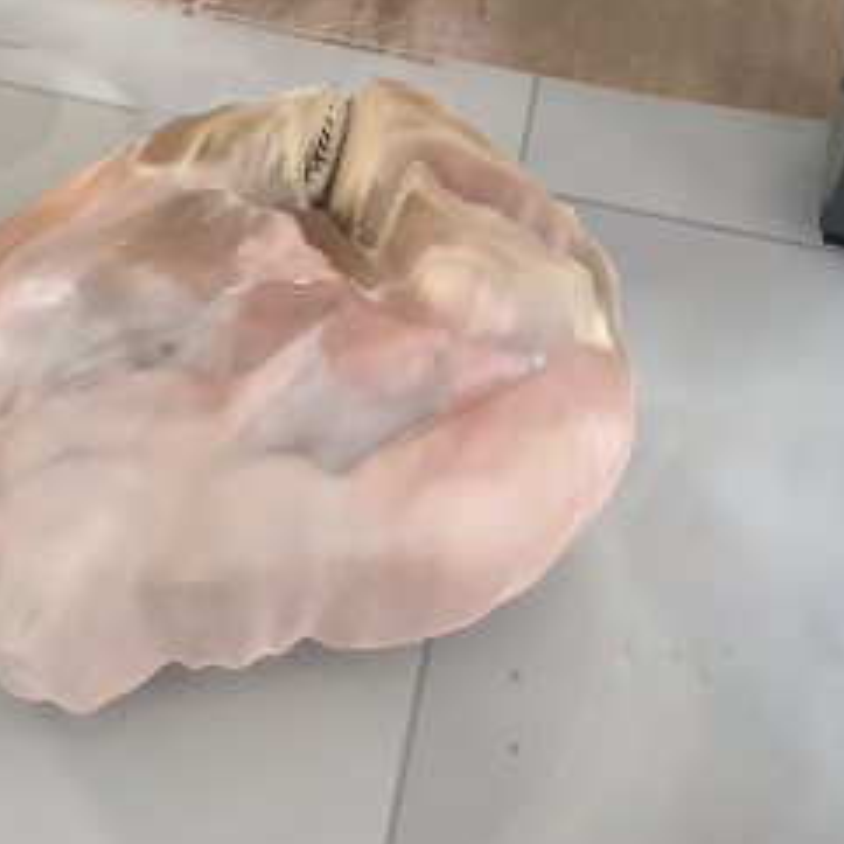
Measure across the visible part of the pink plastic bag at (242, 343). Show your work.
Physical size ~ 15.2 cm
Opposite edges: (194, 116), (306, 636)
Apparent size = sqrt((306 - 194)**2 + (636 - 116)**2) = 532 px
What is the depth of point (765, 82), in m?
0.756
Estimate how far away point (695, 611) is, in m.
0.588
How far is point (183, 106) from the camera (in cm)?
69.6
